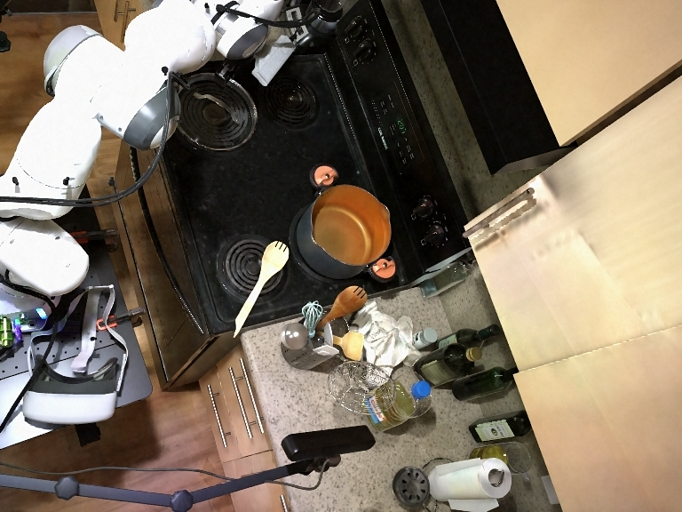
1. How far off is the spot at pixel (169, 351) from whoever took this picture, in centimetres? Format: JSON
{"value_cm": 207}
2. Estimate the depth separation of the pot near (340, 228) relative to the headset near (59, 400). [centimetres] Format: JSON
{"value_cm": 46}
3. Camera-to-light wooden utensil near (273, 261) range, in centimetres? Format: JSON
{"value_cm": 170}
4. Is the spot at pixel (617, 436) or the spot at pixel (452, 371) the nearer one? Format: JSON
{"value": "spot at pixel (617, 436)"}
